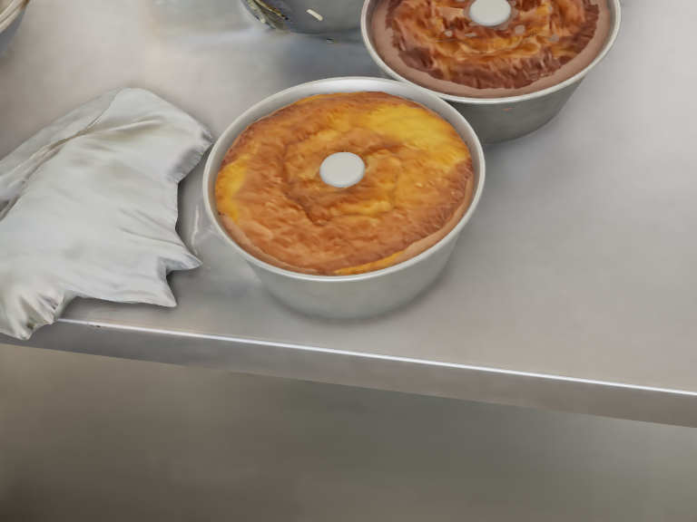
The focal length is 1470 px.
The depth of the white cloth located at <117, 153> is 1115 mm.
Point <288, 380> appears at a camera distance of 1775 mm.
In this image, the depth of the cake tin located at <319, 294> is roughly 994 mm.
